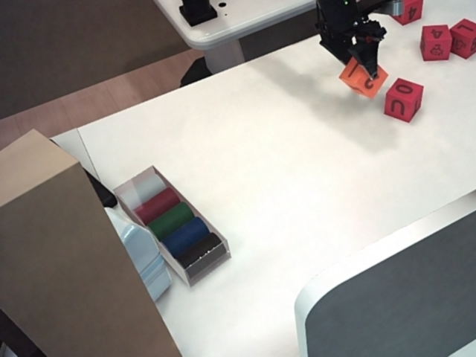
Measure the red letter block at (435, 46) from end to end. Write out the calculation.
Real size: about 7.0 cm
Endpoints: (434, 25), (436, 60)
Apparent size = sqrt((436 - 434)^2 + (60 - 25)^2) = 35 px
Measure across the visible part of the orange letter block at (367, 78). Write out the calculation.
Real size: about 7.0 cm
Endpoints: (346, 65), (380, 87)
Apparent size = sqrt((380 - 346)^2 + (87 - 65)^2) = 40 px
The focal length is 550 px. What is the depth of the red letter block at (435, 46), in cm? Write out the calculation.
Depth = focal length * real size / apparent size = 550 * 7.0 / 35 = 110.0 cm
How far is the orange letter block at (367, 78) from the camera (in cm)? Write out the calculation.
Depth = focal length * real size / apparent size = 550 * 7.0 / 40 = 96.2 cm
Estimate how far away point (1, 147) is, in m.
2.111
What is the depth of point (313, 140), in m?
0.971
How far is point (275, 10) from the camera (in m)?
1.272
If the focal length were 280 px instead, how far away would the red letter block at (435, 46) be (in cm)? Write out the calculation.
Depth = focal length * real size / apparent size = 280 * 7.0 / 35 = 56.0 cm
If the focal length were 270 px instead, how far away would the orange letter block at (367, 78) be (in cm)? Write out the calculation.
Depth = focal length * real size / apparent size = 270 * 7.0 / 40 = 47.2 cm
